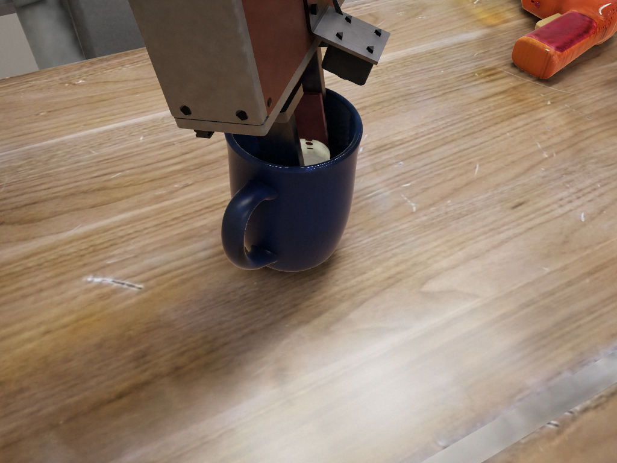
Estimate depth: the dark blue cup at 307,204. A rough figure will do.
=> 0.32m
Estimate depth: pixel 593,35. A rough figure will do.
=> 0.55m
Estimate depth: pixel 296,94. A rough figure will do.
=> 0.27m
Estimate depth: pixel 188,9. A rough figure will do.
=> 0.20m
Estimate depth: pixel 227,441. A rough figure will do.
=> 0.31m
